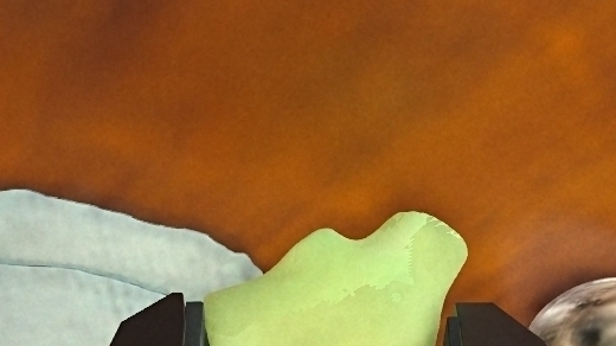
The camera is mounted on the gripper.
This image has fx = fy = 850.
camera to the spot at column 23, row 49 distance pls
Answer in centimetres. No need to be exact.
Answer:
That's 14cm.
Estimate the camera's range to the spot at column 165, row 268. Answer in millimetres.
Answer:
Around 162mm.
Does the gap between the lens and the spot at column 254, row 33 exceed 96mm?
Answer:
yep
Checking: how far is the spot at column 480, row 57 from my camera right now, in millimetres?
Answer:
The spot at column 480, row 57 sits about 146mm away.
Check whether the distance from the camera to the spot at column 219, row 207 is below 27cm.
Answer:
yep
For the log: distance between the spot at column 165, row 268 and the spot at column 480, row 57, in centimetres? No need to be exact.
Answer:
roughly 7cm
